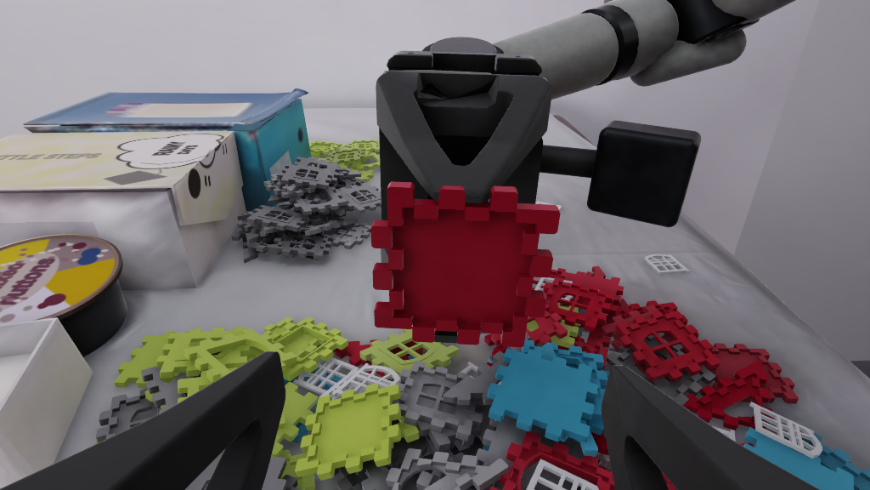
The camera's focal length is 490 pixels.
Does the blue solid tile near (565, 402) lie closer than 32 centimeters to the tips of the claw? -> yes
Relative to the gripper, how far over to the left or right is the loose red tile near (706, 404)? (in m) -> 0.161 meters to the right
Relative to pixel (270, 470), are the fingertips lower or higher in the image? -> higher
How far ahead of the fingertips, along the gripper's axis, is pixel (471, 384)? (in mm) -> 126 millimeters
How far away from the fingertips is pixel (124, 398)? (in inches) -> 10.4 inches
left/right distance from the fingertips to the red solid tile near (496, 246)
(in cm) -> 1.5 centimeters to the right
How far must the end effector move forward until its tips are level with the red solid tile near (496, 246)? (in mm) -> 42 millimeters
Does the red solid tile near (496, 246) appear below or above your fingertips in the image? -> above
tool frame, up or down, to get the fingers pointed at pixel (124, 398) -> down
